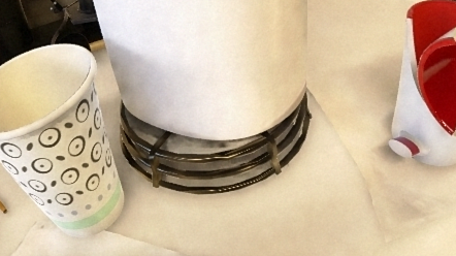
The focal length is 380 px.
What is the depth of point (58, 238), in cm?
23.3
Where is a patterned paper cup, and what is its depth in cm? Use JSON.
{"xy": [15, 107], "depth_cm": 21.7}
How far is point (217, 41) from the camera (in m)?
0.20
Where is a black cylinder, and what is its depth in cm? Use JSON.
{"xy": [8, 12], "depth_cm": 37.4}
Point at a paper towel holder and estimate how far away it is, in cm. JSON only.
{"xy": [133, 133], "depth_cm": 27.2}
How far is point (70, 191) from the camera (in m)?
0.20
